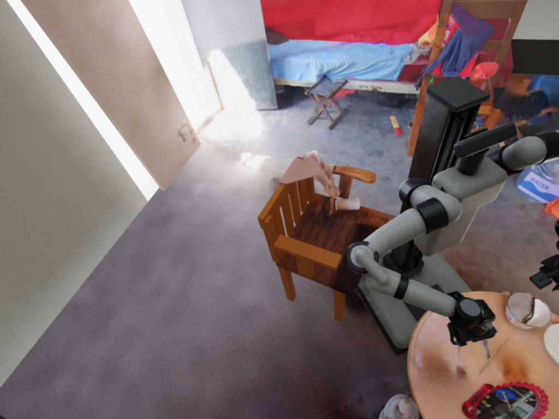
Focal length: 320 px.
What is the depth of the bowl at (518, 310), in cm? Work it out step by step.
Actual span ≈ 12.7 cm
Edges: (528, 292), (528, 328)
Span in pixels = 328 - 292 = 36 px
Distance from the camera = focal length * actual span / span in pixels = 320 * 12.7 / 36 = 112.9 cm
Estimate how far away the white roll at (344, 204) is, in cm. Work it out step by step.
Actual span ≈ 12.3 cm
Edges: (335, 205), (359, 203)
Span in pixels = sqrt((359 - 335)^2 + (205 - 203)^2) = 24 px
Distance from the camera = focal length * actual span / span in pixels = 320 * 12.3 / 24 = 164.0 cm
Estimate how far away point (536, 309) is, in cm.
115.2
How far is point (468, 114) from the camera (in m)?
0.925
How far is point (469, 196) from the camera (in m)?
0.938
